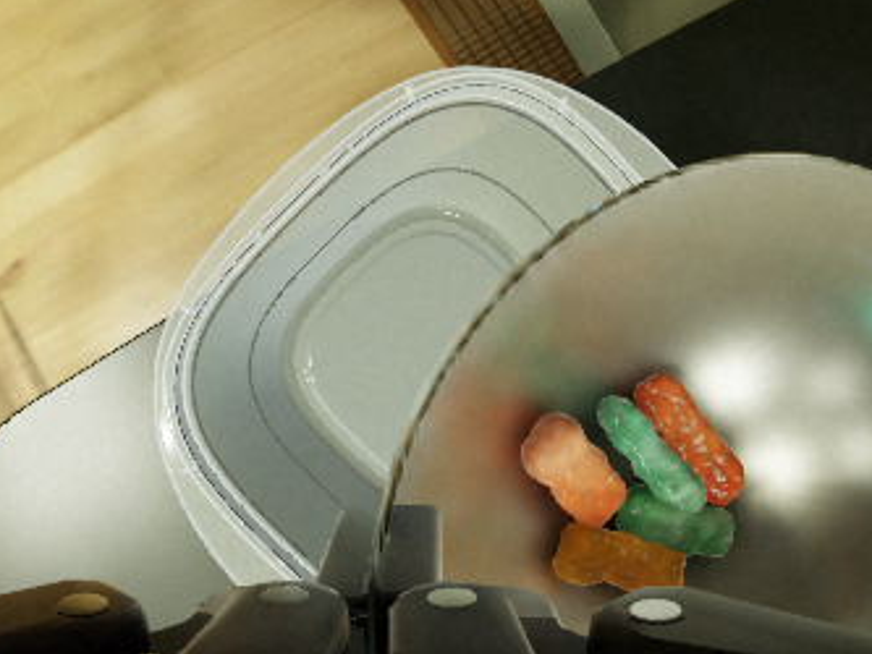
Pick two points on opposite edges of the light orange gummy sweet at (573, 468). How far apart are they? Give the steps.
Actual size ≈ 1.3 cm
Opposite edges: (549, 491), (597, 447)
Size in pixels = √((597 - 549)² + (491 - 447)²) = 65 px
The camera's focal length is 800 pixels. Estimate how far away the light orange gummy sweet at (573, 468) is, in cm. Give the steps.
Depth = focal length · actual size / size in pixels = 800 · 1.3 / 65 = 16.0 cm
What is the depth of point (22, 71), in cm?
95.5
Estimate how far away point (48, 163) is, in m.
0.963
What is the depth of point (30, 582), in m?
0.280
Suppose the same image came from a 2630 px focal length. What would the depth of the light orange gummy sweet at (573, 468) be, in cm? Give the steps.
Depth = focal length · actual size / size in pixels = 2630 · 1.3 / 65 = 52.6 cm
